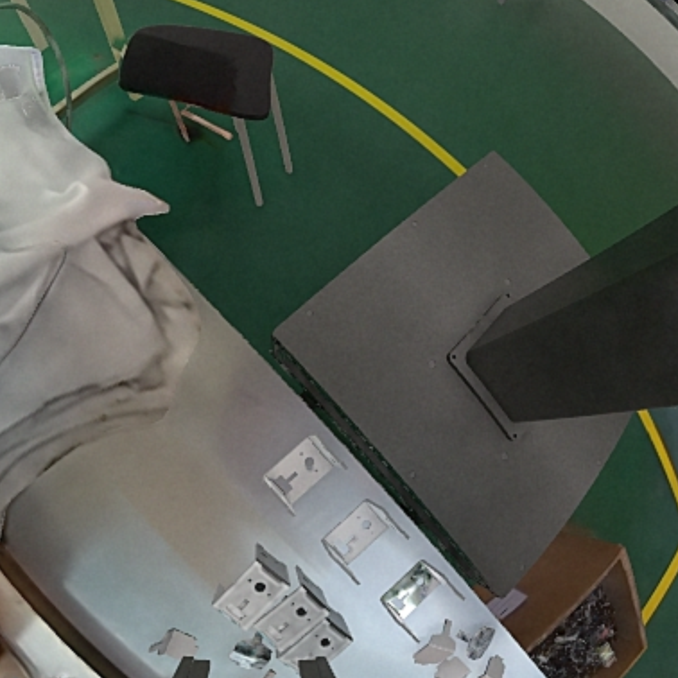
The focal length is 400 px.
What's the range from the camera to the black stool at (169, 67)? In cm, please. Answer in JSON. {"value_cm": 65.1}
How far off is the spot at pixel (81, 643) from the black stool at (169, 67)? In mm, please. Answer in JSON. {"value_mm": 929}
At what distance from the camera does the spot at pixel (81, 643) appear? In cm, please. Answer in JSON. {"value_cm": 14.3}
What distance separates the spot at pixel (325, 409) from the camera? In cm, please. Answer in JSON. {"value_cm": 63.8}
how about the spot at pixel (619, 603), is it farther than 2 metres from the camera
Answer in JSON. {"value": false}
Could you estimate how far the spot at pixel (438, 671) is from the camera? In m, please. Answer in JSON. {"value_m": 0.184}
